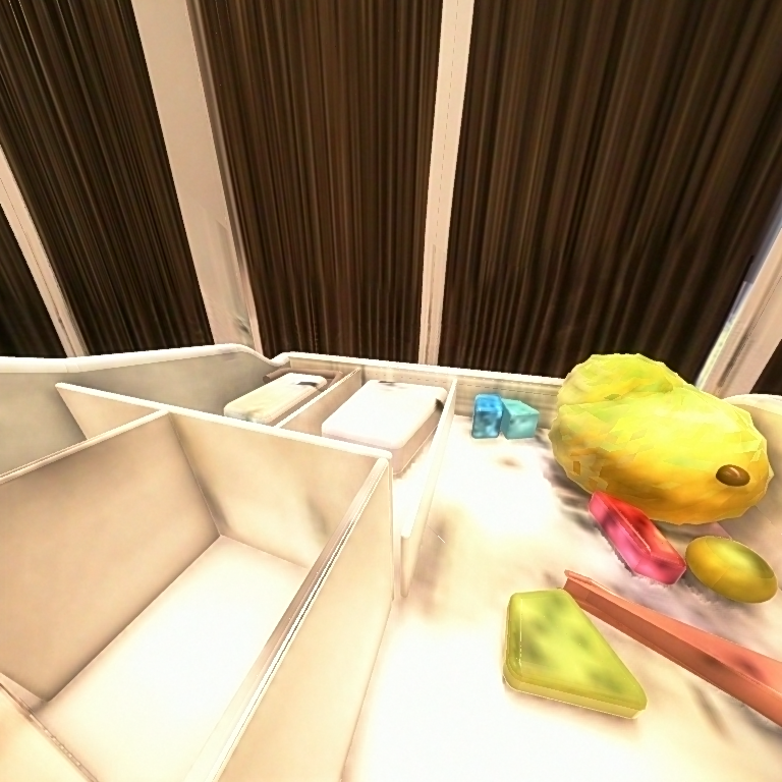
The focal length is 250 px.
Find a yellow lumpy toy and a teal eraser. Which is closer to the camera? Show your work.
Yellow lumpy toy: pixel (638, 451), depth: about 6.9 cm
Teal eraser: pixel (516, 422), depth: about 11.6 cm
Comparison: 6.9 < 11.6
Answer: yellow lumpy toy
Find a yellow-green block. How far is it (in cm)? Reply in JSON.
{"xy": [577, 666], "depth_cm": 4.4}
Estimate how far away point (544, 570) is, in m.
0.07
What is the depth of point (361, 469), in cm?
4.6
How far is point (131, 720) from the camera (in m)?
0.04
